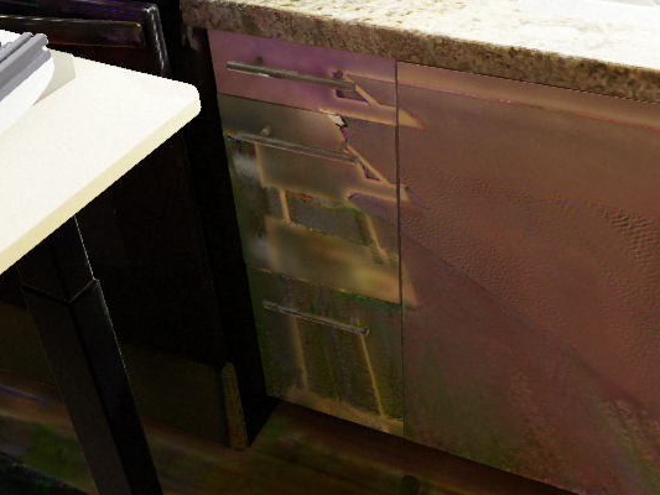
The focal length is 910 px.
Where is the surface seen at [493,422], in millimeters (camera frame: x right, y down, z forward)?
(250, 268, 1386)

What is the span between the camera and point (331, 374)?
4.889 ft

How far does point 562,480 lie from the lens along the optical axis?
4.587ft

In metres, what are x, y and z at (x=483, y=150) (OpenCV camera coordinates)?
(0.185, -0.117, 1.093)

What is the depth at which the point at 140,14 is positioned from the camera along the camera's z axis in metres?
1.075

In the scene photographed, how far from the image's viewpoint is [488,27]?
0.995 metres

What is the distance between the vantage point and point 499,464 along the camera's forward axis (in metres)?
1.441

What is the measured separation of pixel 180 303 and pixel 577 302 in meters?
0.590

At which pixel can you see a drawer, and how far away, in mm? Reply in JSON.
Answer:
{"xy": [311, 227], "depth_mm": 1304}

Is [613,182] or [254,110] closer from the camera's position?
[613,182]

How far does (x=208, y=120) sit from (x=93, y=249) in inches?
11.95

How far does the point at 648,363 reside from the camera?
118.2 centimetres

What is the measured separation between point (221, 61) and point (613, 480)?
2.734 feet

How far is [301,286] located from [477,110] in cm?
44.9

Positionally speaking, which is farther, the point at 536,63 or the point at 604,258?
the point at 604,258

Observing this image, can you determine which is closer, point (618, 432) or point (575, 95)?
point (575, 95)

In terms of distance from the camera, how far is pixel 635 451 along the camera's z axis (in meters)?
1.290

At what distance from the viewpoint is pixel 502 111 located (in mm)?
1050
